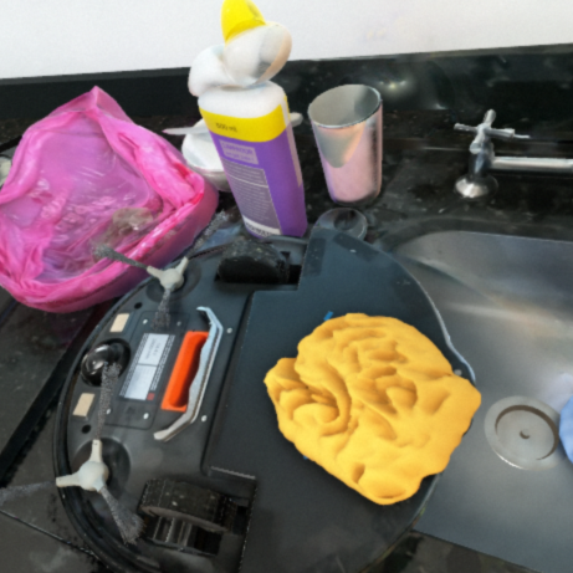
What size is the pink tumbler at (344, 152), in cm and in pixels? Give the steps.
Physical size ≈ 13.3 cm
Edges: (344, 85), (344, 206)
Size in pixels = 206 - 85 = 121 px
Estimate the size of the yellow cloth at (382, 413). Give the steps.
Physical size ≈ 13.2 cm
Edges: (305, 336), (441, 472)
Size in pixels = √((441 - 305)² + (472 - 336)²) = 192 px
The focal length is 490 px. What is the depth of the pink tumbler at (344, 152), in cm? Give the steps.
Depth = focal length · physical size / size in pixels = 490 · 13.3 / 121 = 53.9 cm
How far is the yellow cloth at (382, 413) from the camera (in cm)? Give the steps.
Depth = focal length · physical size / size in pixels = 490 · 13.2 / 192 = 33.7 cm
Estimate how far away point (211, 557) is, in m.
0.325
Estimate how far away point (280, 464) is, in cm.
34.6
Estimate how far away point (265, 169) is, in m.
0.479
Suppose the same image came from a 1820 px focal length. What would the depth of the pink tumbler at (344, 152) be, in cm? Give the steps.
Depth = focal length · physical size / size in pixels = 1820 · 13.3 / 121 = 200.0 cm
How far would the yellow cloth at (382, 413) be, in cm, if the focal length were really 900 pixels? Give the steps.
Depth = focal length · physical size / size in pixels = 900 · 13.2 / 192 = 61.9 cm
